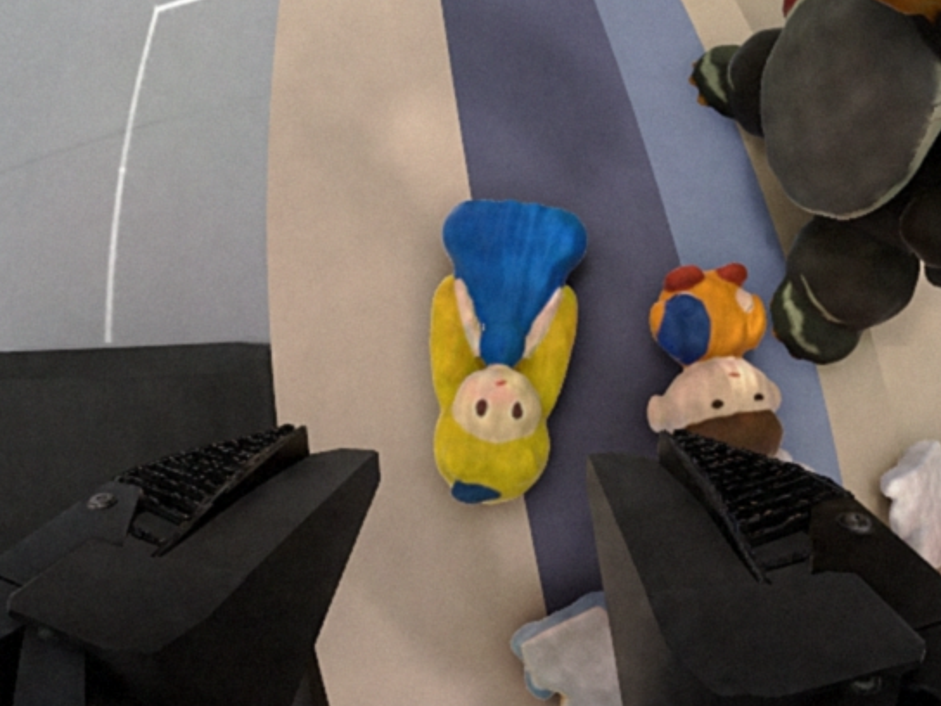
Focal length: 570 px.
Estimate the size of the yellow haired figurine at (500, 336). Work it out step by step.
Physical span ≈ 9.8 cm
Opposite edges: (478, 503), (519, 202)
Span in pixels = √((519 − 478)² + (503 − 202)²) = 304 px
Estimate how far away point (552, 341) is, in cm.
18.2
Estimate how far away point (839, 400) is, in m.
0.202
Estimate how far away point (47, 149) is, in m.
0.666
